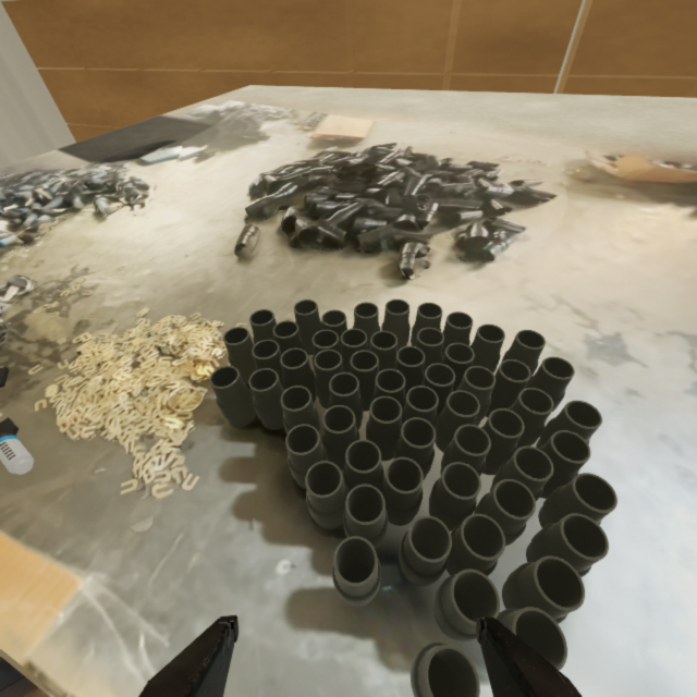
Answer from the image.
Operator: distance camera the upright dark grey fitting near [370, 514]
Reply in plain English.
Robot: The scene depth at the upright dark grey fitting near [370, 514] is 216 millimeters.
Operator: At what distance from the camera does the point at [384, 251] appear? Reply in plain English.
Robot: Looking through the camera, the point at [384, 251] is about 448 millimeters away.
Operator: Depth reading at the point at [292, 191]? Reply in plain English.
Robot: The camera sees the point at [292, 191] at a depth of 565 millimeters.
